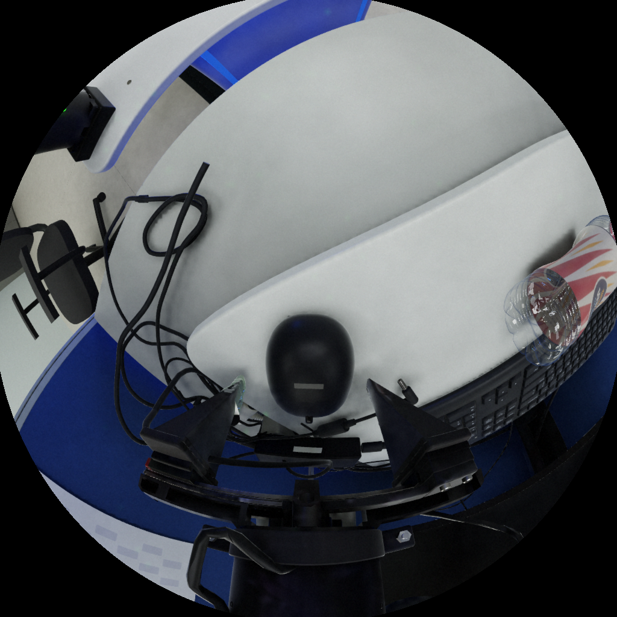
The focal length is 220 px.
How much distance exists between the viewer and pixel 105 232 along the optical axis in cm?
75.2

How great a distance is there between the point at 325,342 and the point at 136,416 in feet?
1.026

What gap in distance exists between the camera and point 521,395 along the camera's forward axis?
0.533ft

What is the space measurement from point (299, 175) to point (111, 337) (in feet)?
1.139

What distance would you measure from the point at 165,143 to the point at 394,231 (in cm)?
112.7

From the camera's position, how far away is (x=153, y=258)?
6.66 inches

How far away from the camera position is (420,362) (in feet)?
0.523

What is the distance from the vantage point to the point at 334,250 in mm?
120

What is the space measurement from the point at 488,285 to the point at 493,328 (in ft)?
0.162

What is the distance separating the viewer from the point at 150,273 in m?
0.178

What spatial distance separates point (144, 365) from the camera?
267 millimetres

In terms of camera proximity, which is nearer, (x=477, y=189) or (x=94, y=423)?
(x=477, y=189)

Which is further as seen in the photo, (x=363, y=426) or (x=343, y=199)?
(x=363, y=426)

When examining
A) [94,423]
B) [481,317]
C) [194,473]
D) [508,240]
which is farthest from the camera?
[94,423]

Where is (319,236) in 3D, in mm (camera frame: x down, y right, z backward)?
(-55, 9, -159)

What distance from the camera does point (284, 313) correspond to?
136 millimetres

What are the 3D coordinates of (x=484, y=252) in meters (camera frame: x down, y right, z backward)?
(-0.036, 0.113, -0.104)
